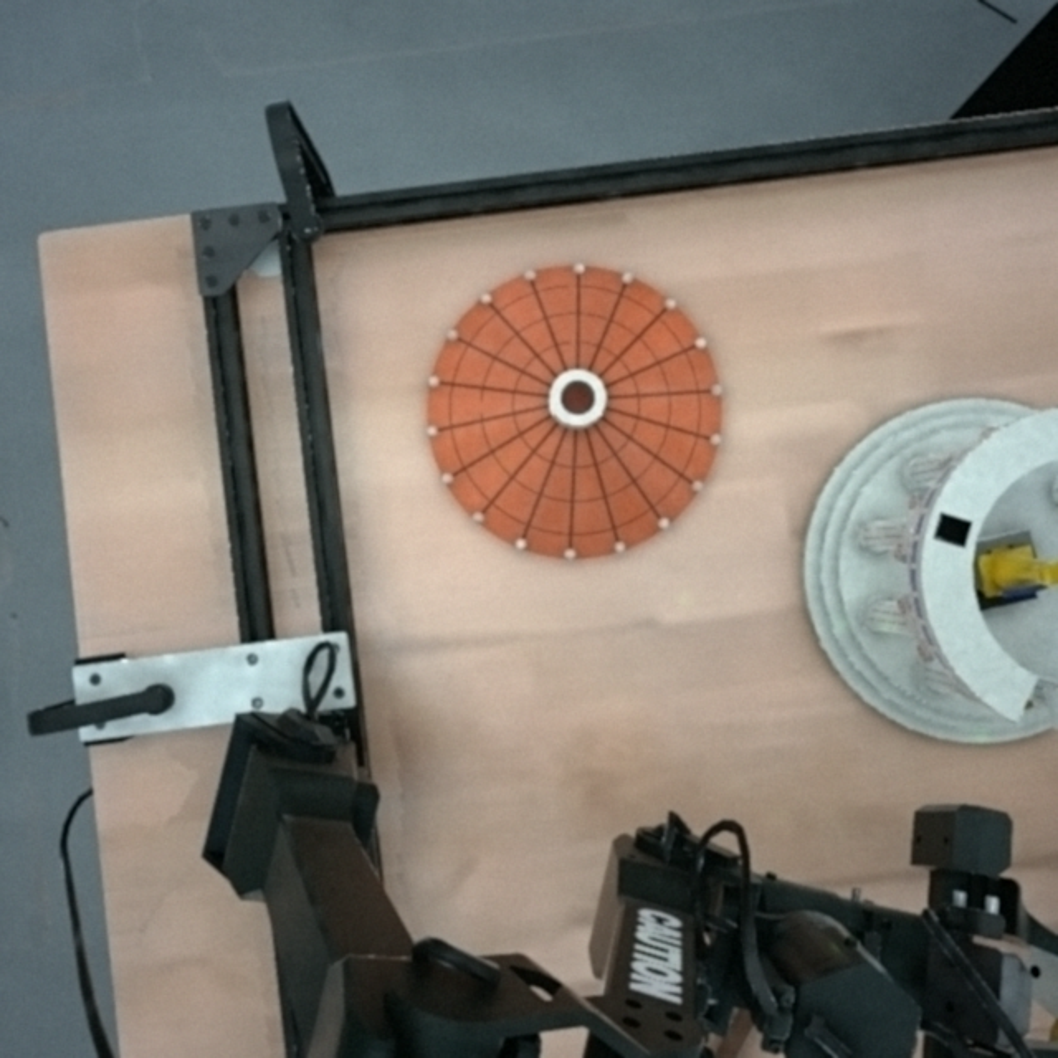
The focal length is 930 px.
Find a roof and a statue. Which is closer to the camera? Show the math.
Roof: pixel (508, 419), depth ≈ 62.3 cm
Statue: pixel (1017, 576), depth ≈ 55.6 cm
Compare the depths: 55.6 < 62.3
Closer: statue
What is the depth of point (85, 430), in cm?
65.4
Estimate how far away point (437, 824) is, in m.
0.643
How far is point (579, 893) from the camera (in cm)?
64.1
